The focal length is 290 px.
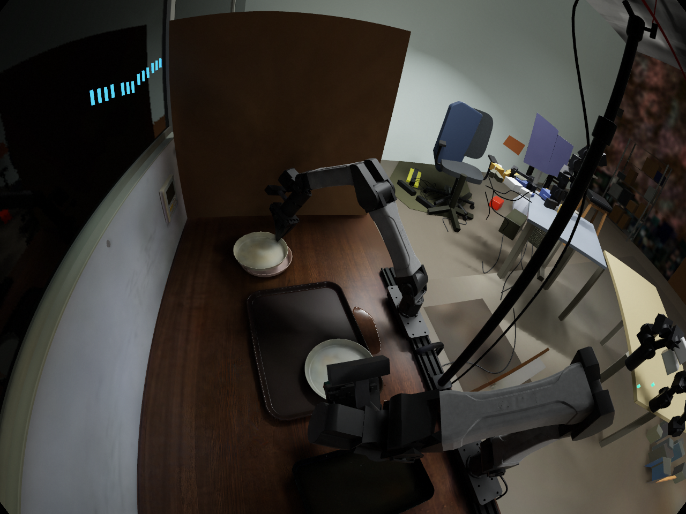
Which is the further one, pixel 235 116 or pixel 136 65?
pixel 235 116

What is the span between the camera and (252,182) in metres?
1.058

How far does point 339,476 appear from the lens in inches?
19.66

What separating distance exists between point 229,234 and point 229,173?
234mm

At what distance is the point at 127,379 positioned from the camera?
48.9cm

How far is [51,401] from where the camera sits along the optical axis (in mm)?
227

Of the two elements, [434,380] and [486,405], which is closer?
[486,405]

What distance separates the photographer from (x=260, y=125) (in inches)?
35.75

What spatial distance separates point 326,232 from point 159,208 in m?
0.634

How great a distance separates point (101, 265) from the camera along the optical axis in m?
0.437

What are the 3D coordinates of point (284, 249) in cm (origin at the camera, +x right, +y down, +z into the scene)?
(-20.1, -2.5, 98.0)

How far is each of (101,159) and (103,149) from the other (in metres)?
0.025

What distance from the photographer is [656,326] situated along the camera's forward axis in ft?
2.192

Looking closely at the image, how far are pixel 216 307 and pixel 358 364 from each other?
565mm

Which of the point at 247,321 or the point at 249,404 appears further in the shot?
the point at 247,321

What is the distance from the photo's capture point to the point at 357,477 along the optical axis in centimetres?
50.1

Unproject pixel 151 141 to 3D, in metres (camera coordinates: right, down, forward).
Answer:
(-0.608, -0.368, 0.735)
